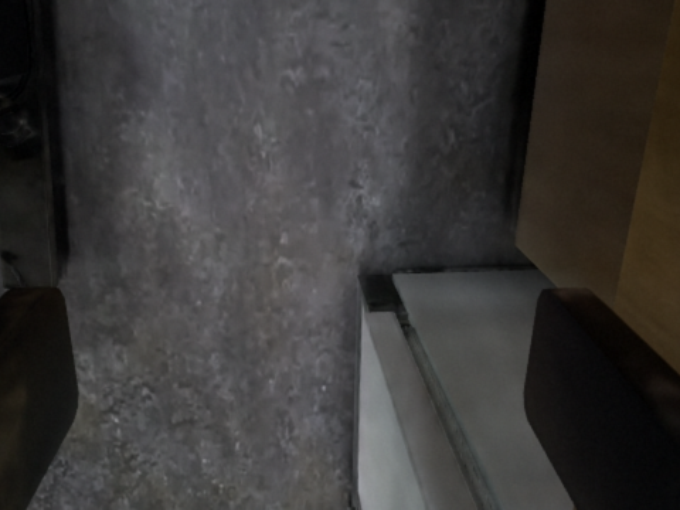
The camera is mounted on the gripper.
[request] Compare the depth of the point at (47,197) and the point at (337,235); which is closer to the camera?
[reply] The point at (47,197).
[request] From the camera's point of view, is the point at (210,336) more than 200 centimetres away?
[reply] No.
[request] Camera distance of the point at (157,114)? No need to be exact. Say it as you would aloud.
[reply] Eighty centimetres.
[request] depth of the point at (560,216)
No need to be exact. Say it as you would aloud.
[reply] Sixty-seven centimetres.
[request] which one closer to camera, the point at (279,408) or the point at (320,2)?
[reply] The point at (320,2).
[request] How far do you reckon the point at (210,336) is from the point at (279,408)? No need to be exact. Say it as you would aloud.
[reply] Seventeen centimetres.
